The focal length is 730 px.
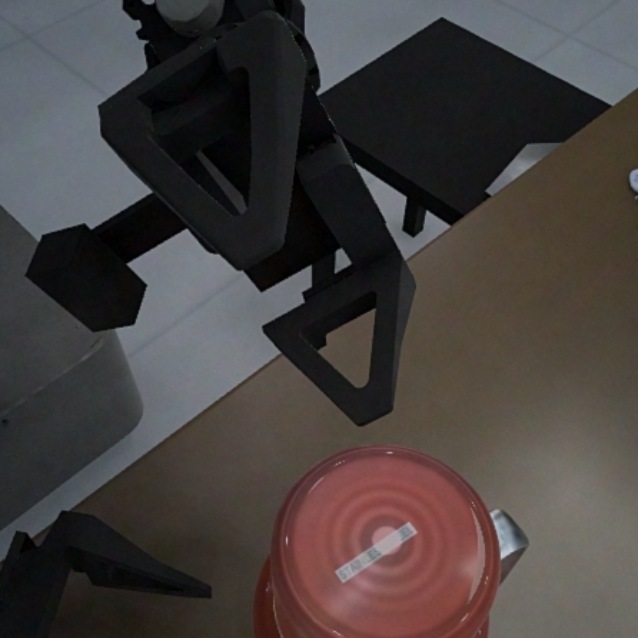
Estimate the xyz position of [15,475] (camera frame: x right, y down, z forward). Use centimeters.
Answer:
(-35.0, 18.0, 82.2)

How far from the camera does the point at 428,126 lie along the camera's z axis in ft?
2.782

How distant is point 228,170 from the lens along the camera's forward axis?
0.290m

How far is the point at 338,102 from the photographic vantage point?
2.866 feet

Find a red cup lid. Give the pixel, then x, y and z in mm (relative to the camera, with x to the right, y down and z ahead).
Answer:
(388, 550), at (18, 60, 184)

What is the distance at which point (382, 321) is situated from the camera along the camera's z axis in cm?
28.7

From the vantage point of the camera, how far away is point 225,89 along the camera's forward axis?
0.756 feet

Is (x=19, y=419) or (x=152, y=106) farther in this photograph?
(x=19, y=419)

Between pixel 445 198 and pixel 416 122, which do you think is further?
pixel 416 122

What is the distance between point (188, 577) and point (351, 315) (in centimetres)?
17.6

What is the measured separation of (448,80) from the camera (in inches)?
35.39

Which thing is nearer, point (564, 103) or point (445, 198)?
point (445, 198)

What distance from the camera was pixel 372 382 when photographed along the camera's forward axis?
10.63 inches

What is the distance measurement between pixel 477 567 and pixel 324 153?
16.4 cm

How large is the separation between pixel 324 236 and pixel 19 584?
226 mm

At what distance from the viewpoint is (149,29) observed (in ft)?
1.177

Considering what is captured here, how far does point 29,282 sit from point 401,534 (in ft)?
2.526

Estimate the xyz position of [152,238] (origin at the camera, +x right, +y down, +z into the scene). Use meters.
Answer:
(-0.072, -0.035, 0.320)
